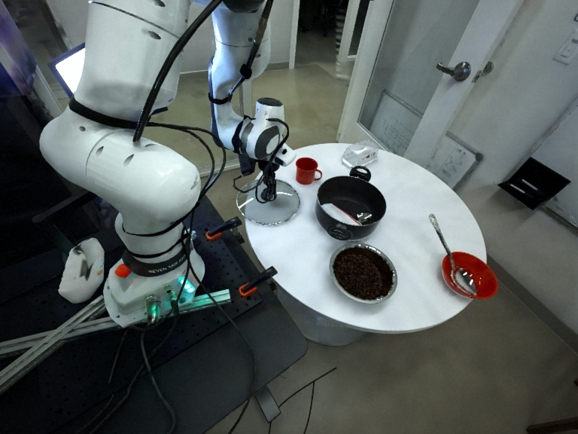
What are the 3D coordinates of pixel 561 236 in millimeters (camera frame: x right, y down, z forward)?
(1412, 99, 1391)

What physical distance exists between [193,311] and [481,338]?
1.627 metres

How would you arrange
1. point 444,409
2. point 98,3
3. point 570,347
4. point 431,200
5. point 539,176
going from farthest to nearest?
point 570,347
point 539,176
point 444,409
point 431,200
point 98,3

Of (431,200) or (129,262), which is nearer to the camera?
(129,262)

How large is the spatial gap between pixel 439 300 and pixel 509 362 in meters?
1.062

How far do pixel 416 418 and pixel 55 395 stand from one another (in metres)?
1.390

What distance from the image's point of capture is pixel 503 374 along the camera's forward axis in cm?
139.2

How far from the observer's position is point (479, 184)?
1.682 metres

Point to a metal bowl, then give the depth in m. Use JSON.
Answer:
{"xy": [387, 270], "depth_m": 0.815}

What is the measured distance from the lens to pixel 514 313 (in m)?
1.620

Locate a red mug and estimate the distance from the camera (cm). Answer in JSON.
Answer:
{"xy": [306, 176], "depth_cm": 108.9}

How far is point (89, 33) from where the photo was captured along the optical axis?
1.045 feet

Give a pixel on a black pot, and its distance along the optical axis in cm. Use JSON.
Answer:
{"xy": [348, 199], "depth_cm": 108.4}

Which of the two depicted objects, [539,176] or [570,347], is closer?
[539,176]

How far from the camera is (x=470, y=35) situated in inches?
51.64

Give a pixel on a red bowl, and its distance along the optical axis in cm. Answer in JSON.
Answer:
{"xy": [490, 282], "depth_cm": 84.0}

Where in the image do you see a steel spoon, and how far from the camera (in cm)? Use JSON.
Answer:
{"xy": [463, 281], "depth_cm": 87.0}

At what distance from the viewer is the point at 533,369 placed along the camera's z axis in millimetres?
1418

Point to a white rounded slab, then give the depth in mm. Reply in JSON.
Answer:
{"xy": [83, 276], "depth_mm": 588}

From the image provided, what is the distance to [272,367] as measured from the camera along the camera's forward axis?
0.592 m

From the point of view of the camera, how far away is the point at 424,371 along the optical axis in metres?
1.370

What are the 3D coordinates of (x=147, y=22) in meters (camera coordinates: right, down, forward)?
(-0.166, -0.226, 0.314)

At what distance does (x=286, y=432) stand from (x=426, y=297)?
87.8 centimetres
